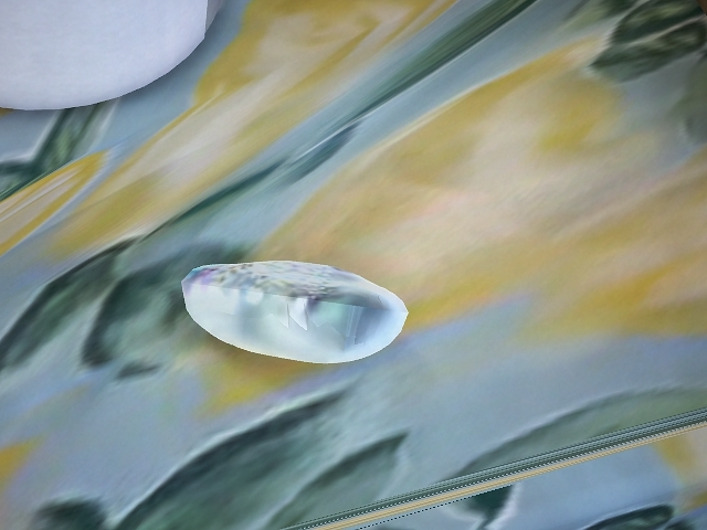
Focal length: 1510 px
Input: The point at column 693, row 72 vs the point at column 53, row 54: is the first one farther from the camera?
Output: Yes.
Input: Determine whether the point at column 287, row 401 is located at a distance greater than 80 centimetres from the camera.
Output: No.
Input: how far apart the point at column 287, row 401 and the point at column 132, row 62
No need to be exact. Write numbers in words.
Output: Eleven centimetres.
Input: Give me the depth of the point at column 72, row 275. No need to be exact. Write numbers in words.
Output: Forty centimetres.
